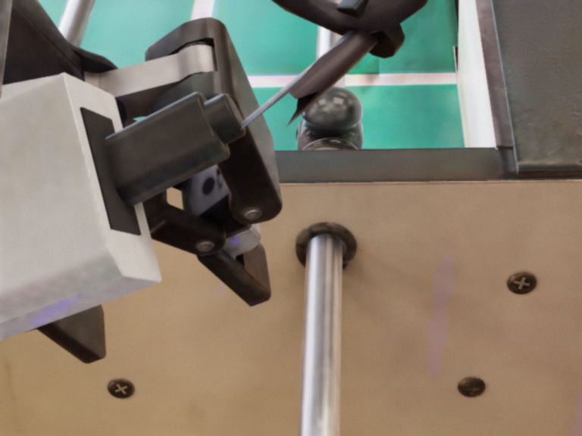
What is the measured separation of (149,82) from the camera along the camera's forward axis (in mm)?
339

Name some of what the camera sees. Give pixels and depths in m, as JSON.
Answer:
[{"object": "foosball rod", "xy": [327, 277], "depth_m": 0.568}]

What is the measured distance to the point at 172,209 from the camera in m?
0.37

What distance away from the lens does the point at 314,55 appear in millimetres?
885

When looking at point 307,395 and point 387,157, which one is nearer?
point 307,395

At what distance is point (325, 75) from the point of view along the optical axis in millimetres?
238

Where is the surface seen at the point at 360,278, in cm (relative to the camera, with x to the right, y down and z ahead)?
(3.1, 2.7, 60.8)

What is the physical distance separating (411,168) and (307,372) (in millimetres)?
110

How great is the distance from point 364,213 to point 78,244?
14.38 inches

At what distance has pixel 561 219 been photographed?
584mm

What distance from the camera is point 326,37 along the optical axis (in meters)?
0.73

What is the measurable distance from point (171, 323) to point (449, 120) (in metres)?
0.26

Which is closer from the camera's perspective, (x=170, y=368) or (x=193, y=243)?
(x=193, y=243)

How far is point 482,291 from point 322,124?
108 millimetres

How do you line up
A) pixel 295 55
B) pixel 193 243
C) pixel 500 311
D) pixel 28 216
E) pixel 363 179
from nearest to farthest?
pixel 28 216
pixel 193 243
pixel 363 179
pixel 500 311
pixel 295 55

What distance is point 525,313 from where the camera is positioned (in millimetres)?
616

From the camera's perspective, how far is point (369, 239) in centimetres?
59.4

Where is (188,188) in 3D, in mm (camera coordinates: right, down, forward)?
(-30, -8, 391)
